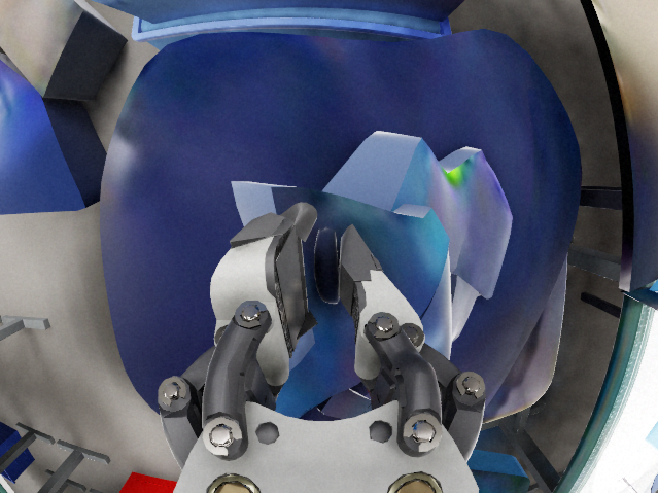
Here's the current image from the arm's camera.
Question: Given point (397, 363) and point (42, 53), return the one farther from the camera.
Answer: Point (42, 53).

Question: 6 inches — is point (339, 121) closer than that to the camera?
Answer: No.

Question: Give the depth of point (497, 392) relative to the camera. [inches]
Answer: 16.0 inches.

